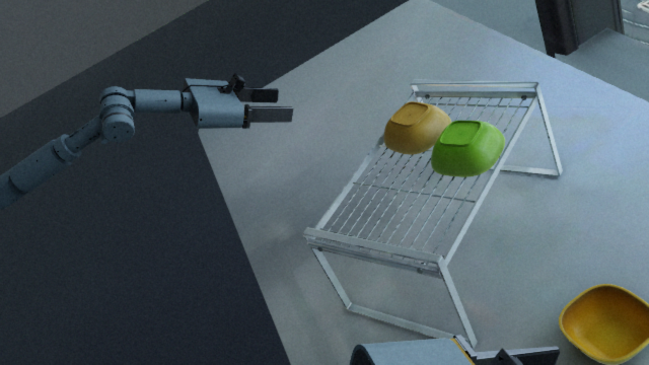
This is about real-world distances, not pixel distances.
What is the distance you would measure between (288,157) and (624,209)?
67.9 cm

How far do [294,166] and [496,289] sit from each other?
0.554 meters

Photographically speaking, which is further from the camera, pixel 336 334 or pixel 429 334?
pixel 336 334

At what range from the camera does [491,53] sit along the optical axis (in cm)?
126.0

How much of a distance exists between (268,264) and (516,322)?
17.82 inches

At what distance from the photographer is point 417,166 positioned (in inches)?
42.78

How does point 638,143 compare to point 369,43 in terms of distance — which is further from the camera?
point 369,43

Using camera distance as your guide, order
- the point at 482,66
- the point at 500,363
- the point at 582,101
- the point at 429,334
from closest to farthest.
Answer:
the point at 500,363 → the point at 429,334 → the point at 582,101 → the point at 482,66

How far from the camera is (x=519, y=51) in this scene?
1222 mm

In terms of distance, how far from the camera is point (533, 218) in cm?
88.6

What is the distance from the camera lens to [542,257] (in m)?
0.830

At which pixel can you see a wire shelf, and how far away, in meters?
[351,251], 0.765 meters

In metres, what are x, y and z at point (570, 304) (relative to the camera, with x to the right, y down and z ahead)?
(0.295, 0.146, 0.718)

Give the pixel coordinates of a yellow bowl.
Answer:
(616, 335)

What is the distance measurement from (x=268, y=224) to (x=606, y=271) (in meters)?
0.602

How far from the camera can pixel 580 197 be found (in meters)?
0.879

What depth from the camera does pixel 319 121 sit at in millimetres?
1347

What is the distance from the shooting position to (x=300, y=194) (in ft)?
3.850

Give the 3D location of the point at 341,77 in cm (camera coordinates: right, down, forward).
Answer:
(4.1, -25.5, 145.6)
